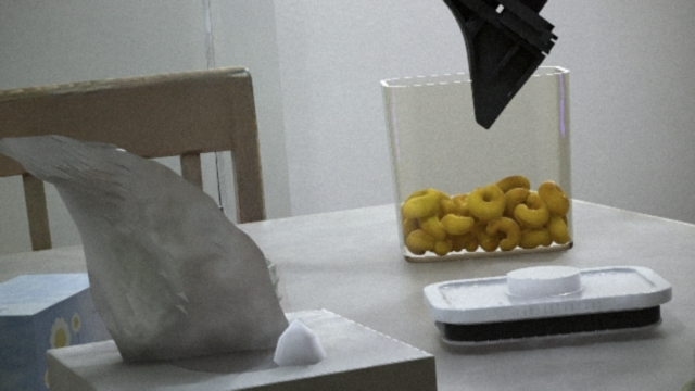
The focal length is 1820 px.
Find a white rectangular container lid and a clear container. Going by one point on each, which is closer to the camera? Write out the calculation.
White rectangular container lid: at (498, 318), depth ≈ 117.7 cm
Clear container: at (439, 142), depth ≈ 152.0 cm
Compare the depths: 117.7 < 152.0
Closer: white rectangular container lid
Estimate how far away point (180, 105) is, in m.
2.187
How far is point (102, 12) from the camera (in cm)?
317.8
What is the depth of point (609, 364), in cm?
112.9
